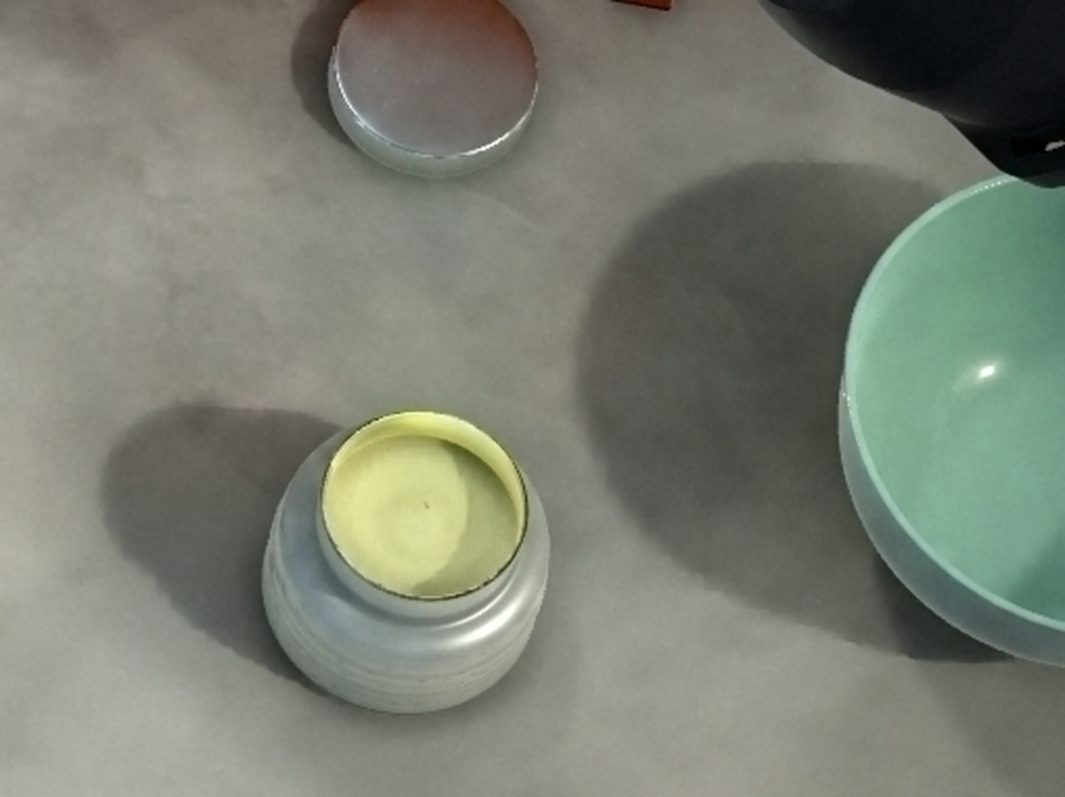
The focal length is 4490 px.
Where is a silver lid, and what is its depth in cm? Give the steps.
Location: (459, 63)
Edge pixels: (328, 88), (537, 88)
Apparent size = 537 - 328 = 209 px
True size ≈ 6.4 cm
Distance = focal length * true size / apparent size = 4490 * 6.4 / 209 = 137.5 cm
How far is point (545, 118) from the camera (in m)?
1.384
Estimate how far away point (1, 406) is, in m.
1.326
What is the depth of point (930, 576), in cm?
126.3
